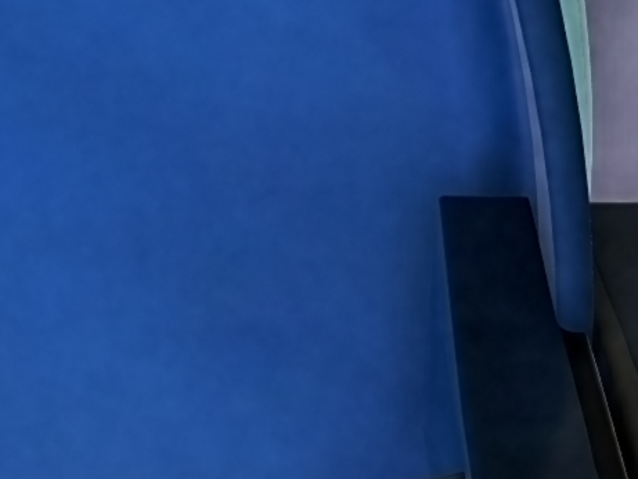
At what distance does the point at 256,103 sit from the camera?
0.079 meters

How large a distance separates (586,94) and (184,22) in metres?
0.031

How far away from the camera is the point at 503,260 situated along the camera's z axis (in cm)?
6.1

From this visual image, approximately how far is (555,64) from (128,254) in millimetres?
54

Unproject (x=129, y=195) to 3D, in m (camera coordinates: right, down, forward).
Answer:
(-0.016, -0.004, 0.089)

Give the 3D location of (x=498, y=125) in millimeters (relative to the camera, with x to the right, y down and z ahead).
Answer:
(13, -8, 71)

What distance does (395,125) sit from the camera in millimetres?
75

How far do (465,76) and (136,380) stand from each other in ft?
0.160

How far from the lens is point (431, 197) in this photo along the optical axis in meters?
0.077

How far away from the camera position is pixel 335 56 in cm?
7.4

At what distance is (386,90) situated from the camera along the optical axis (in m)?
0.074

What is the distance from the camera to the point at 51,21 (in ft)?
0.272

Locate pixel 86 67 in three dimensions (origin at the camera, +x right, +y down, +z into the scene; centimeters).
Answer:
(-1.9, -1.4, 8.4)

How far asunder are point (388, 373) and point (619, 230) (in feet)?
0.097

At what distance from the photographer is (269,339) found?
92mm

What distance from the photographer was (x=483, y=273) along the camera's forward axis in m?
0.060
